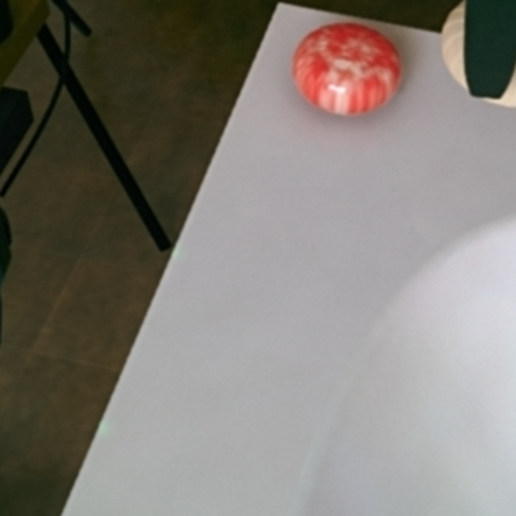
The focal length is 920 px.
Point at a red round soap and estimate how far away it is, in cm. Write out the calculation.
Location: (359, 84)
Endpoints: (292, 69), (401, 69)
Size in pixels = 401 - 292 = 109 px
True size: about 5.1 cm
Depth = focal length * true size / size in pixels = 920 * 5.1 / 109 = 43.0 cm
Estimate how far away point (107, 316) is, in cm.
135.5
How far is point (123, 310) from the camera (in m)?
1.36
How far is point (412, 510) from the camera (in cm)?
35.5
